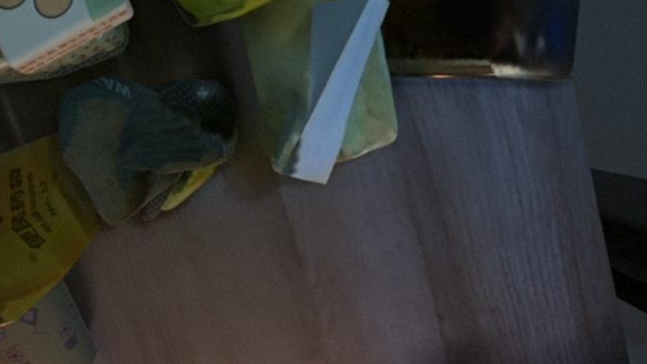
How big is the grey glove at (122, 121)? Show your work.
Actual size ≈ 8.7 cm
Edges: (95, 78), (165, 188)
Size in the image = sqrt((165 - 95)^2 + (188 - 78)^2) = 130 px
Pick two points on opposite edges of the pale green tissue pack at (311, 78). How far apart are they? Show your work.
Actual size ≈ 9.0 cm
Edges: (256, 91), (386, 62)
Size in the image = sqrt((386 - 256)^2 + (91 - 62)^2) = 133 px
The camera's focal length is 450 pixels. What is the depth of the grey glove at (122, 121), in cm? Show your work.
Depth = focal length * actual size / size in the image = 450 * 8.7 / 130 = 30.1 cm
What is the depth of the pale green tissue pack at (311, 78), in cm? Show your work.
Depth = focal length * actual size / size in the image = 450 * 9.0 / 133 = 30.5 cm
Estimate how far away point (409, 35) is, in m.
0.328
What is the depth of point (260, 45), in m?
0.299
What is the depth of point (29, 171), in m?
0.280
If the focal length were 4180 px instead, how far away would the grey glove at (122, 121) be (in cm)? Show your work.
Depth = focal length * actual size / size in the image = 4180 * 8.7 / 130 = 279.7 cm
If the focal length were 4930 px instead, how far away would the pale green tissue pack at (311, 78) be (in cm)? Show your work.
Depth = focal length * actual size / size in the image = 4930 * 9.0 / 133 = 333.6 cm
